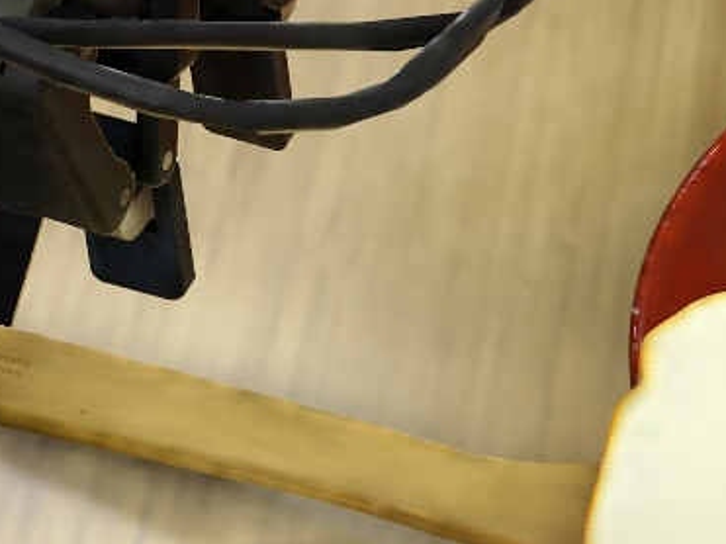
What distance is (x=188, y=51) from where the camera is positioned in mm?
731

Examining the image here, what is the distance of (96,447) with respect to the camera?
84.6 centimetres

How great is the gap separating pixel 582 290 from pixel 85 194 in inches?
8.12

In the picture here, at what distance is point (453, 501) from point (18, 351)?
0.379 feet

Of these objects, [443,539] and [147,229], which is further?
[443,539]

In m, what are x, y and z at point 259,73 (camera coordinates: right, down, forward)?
(-0.022, -0.043, 0.794)

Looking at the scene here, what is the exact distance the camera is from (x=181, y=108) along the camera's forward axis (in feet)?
1.926

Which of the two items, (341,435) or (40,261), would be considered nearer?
(341,435)

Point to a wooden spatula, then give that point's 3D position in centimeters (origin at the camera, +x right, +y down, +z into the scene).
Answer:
(333, 449), at (-0.7, 3.9, 82.4)

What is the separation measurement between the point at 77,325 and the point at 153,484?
0.054 meters

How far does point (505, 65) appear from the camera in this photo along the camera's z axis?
94.6 centimetres

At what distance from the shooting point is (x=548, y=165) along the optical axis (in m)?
0.921

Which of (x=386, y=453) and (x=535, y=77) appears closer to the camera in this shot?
(x=386, y=453)

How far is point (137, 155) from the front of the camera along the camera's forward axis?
74.0 cm

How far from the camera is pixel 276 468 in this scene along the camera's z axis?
2.703 ft

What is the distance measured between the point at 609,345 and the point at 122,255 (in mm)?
151

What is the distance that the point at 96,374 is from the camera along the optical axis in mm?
850

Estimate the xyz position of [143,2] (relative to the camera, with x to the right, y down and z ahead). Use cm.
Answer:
(-4.3, -5.2, 72.3)
